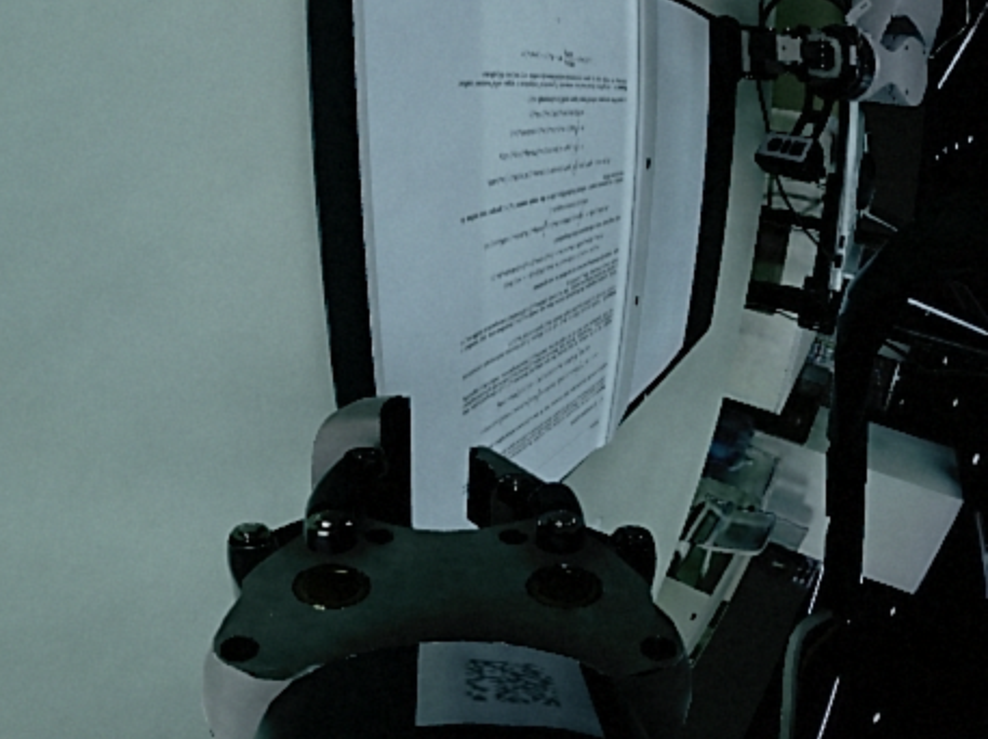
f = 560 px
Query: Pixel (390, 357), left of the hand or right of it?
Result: left
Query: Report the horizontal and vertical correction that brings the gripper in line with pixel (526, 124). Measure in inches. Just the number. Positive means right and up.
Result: (+1.4, +4.9)
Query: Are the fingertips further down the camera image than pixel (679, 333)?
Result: yes
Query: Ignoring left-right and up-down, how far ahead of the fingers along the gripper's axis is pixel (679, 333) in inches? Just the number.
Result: 11.4
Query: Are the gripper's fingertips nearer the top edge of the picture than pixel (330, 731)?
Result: yes
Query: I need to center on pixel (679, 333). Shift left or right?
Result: right
